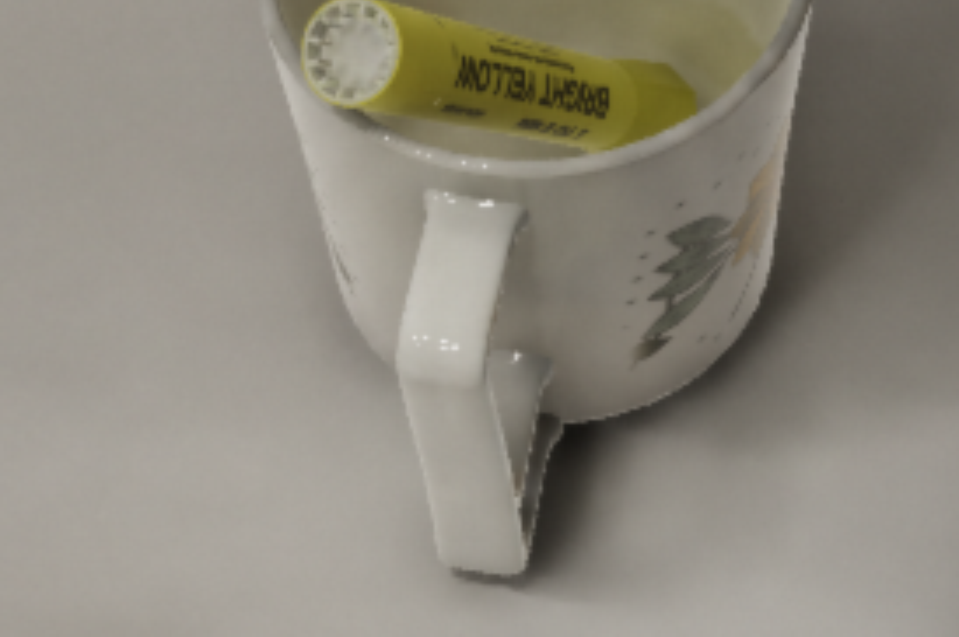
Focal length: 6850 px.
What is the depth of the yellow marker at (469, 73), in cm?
113.1
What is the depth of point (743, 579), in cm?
116.8
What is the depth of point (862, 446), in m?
1.184
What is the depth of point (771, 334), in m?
1.199
